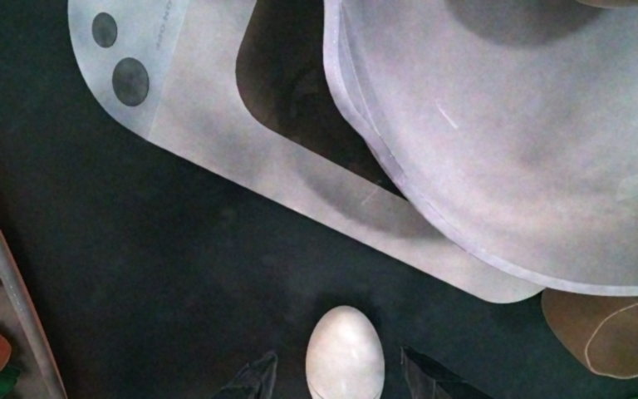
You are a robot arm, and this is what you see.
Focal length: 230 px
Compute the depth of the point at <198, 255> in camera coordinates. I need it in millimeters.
114 millimetres

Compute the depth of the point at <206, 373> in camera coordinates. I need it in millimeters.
136 millimetres

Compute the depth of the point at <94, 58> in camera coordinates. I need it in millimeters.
67 millimetres

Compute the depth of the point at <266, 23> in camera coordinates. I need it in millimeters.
58 millimetres

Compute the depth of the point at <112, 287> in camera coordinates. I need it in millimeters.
118 millimetres

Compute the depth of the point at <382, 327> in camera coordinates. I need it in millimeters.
128 millimetres

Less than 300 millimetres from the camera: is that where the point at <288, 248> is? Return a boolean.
True

